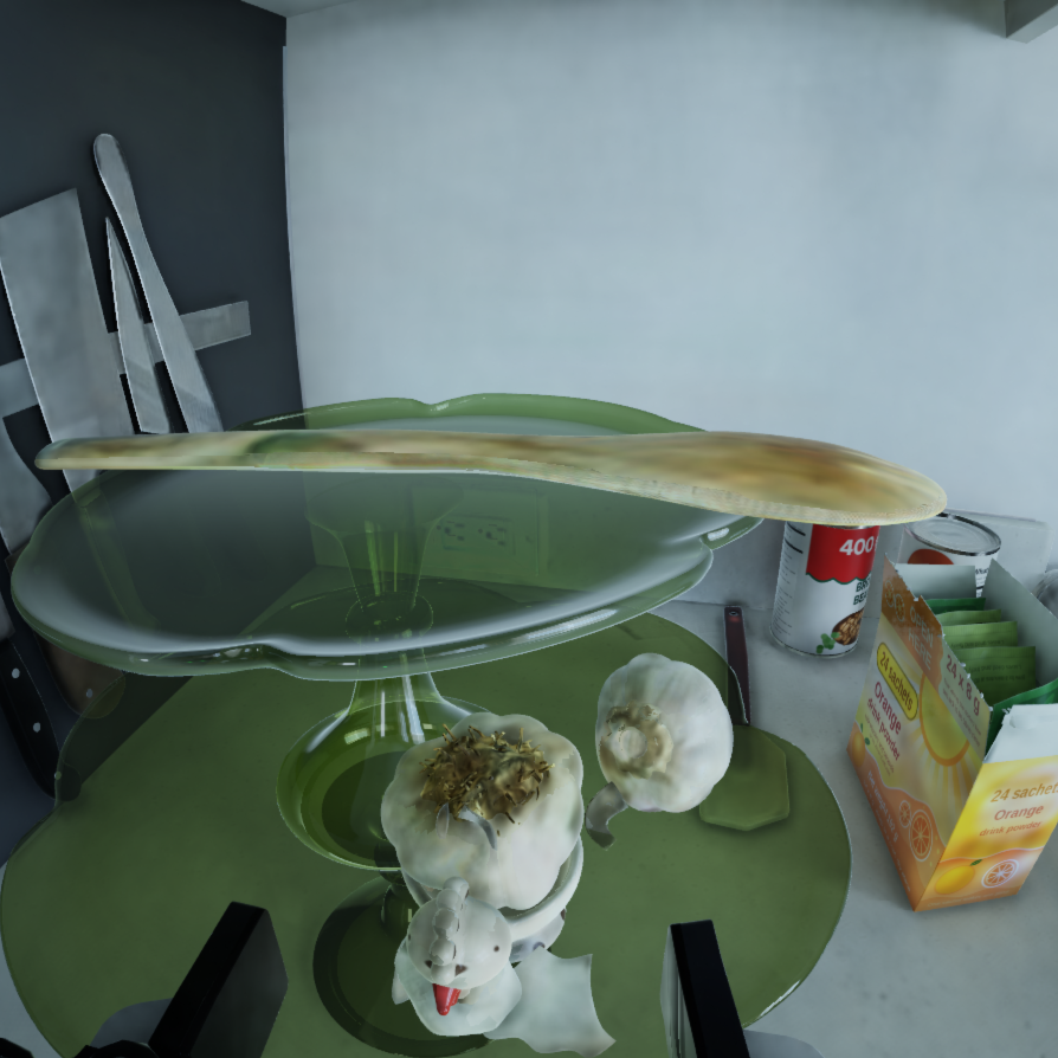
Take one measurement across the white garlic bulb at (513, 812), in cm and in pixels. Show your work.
Physical size ≈ 5.0 cm
Endpoints: (395, 775), (579, 833)
Apparent size = √((579 - 395)² + (833 - 775)²) = 193 px
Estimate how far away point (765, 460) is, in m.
0.157
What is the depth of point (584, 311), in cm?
54.5
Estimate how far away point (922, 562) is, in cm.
45.5
